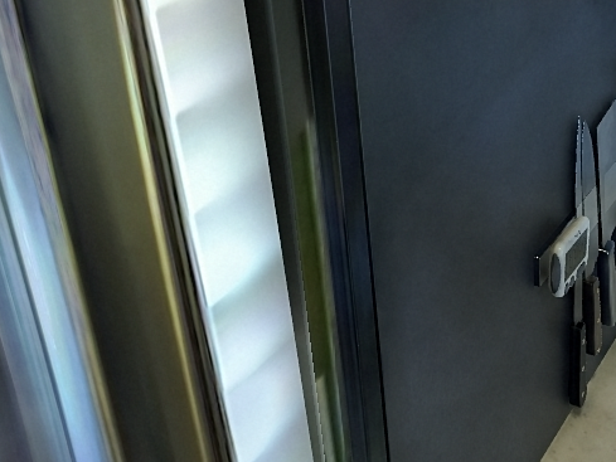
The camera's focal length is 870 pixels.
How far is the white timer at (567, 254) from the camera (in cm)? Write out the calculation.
True span ≈ 7.1 cm
Edge pixels: (565, 293), (570, 223)
Span in pixels = √((570 − 565)² + (293 − 223)²) = 70 px
Depth = focal length × true span ÷ span in pixels = 870 × 7.1 ÷ 70 = 88.2 cm
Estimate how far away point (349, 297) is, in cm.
61.0
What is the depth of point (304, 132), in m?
0.577
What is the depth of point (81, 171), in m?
0.526
